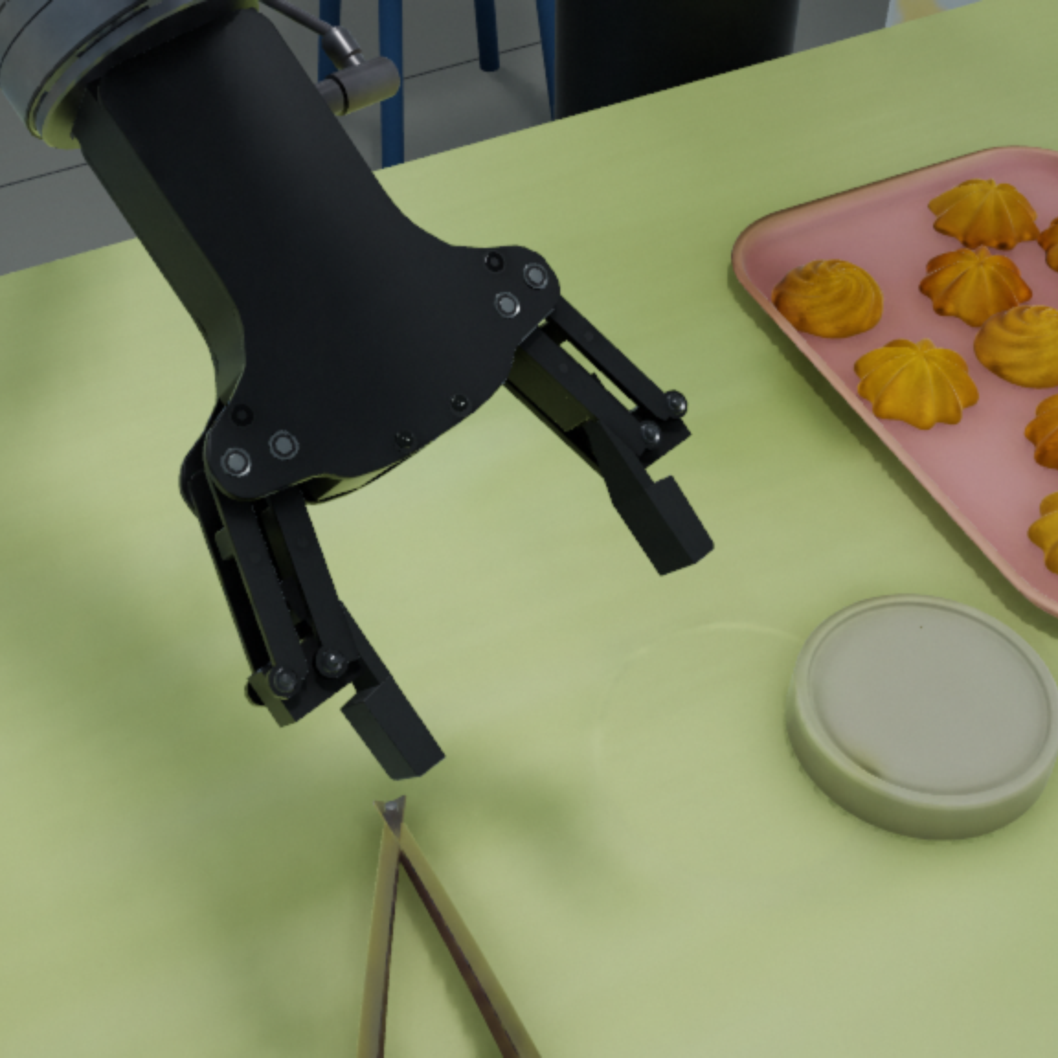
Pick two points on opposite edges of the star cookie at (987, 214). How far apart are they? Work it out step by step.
Actual span ≈ 4.2 cm
Opposite edges: (933, 214), (1037, 214)
Span in pixels = 1037 - 933 = 104 px
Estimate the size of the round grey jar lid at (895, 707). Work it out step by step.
Actual span ≈ 7.7 cm
Opposite edges: (793, 673), (1056, 761)
Span in pixels = √((1056 - 793)² + (761 - 673)²) = 277 px
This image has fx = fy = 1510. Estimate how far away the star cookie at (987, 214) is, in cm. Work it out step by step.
Distance = focal length × actual span / span in pixels = 1510 × 4.2 / 104 = 61.0 cm
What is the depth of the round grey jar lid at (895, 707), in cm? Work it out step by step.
Distance = focal length × actual span / span in pixels = 1510 × 7.7 / 277 = 42.0 cm
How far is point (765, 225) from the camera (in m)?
0.62
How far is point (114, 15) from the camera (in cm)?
29.1
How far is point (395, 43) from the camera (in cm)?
176.2
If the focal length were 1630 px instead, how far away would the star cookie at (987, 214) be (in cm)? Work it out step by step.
Distance = focal length × actual span / span in pixels = 1630 × 4.2 / 104 = 65.8 cm
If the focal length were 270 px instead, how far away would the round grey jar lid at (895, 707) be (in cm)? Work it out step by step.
Distance = focal length × actual span / span in pixels = 270 × 7.7 / 277 = 7.5 cm
